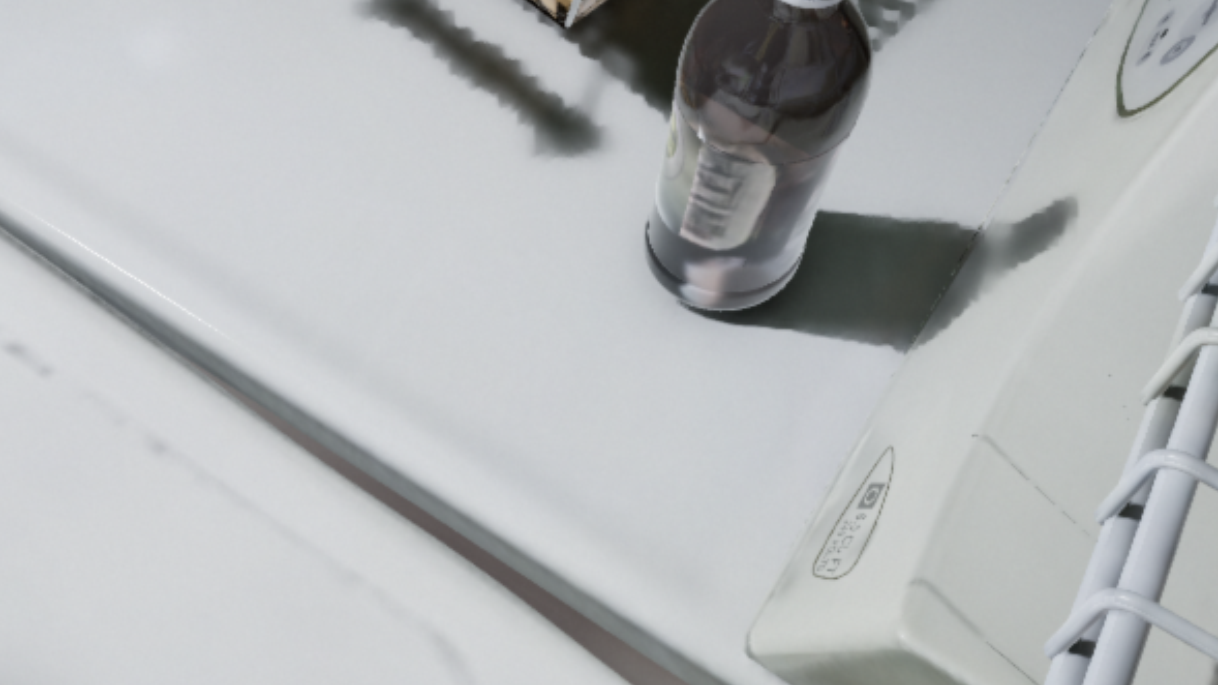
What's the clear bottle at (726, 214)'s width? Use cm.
Around 6.1 cm, I'd say.

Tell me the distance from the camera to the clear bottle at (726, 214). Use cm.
I'd estimate 52.2 cm.

